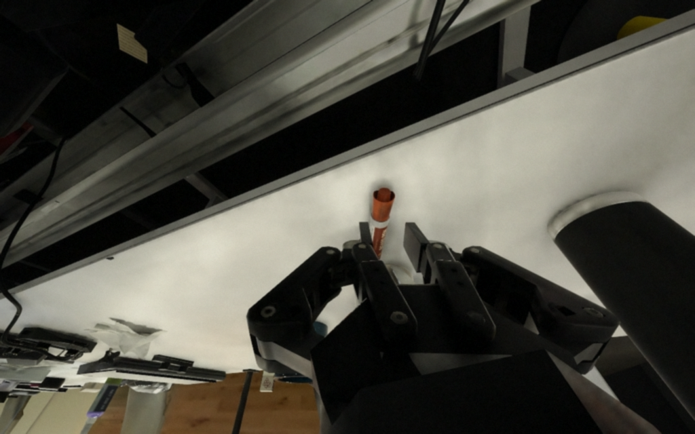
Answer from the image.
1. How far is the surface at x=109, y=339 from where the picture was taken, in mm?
Somewhere near 507 mm.
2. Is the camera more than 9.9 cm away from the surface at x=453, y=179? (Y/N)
Y
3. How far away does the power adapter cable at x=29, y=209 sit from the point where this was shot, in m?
Looks like 0.372 m.
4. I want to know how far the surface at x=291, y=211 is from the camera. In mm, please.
That's 212 mm.
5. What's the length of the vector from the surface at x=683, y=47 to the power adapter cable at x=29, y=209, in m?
The distance is about 0.774 m.
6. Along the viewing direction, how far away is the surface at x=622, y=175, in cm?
The depth is 18.3 cm.
